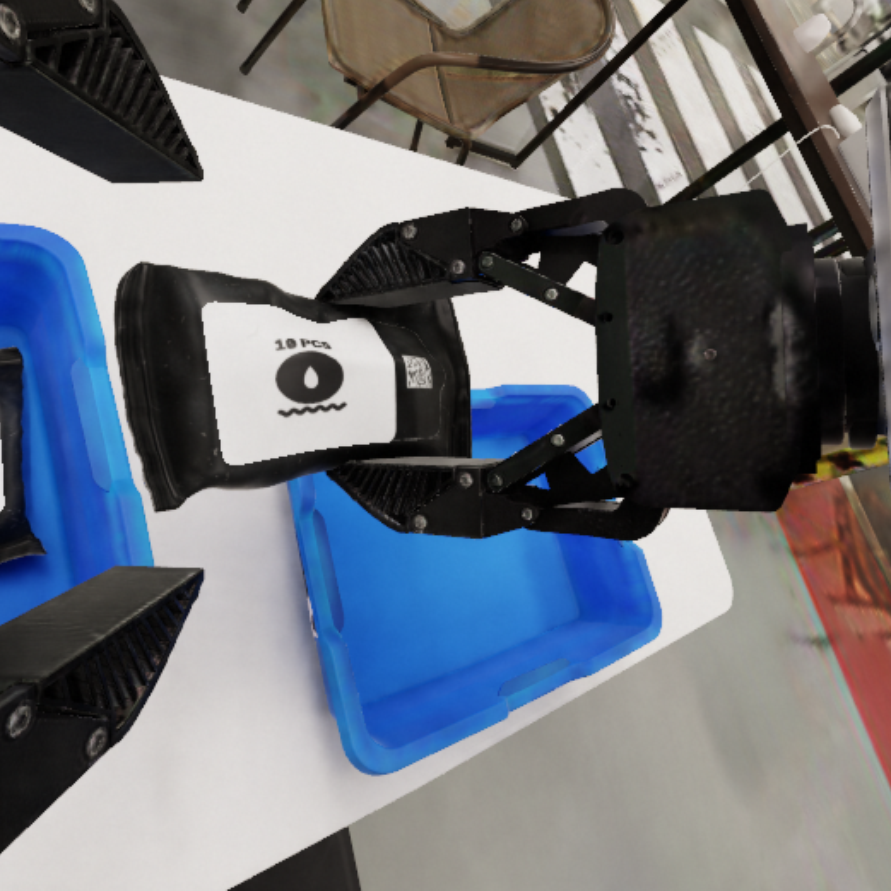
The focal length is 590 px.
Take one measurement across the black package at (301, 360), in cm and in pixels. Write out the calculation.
True span ≈ 13.3 cm
Opposite edges: (123, 392), (459, 332)
Apparent span = √((459 − 123)² + (392 − 332)²) = 341 px
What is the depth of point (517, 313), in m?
0.693
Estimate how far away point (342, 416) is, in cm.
21.5
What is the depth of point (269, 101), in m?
1.640
